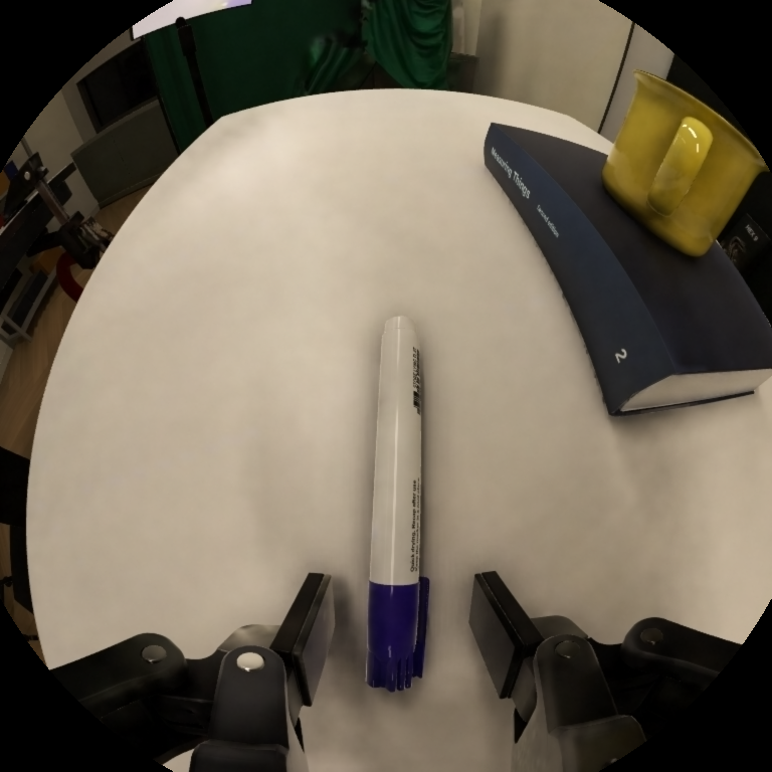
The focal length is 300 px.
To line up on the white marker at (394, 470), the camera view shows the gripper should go up.
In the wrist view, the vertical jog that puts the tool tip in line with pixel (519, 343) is four inches up.
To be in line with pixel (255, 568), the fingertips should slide two inches to the left.
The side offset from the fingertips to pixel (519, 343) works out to two inches to the right.
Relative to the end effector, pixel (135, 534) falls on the left.
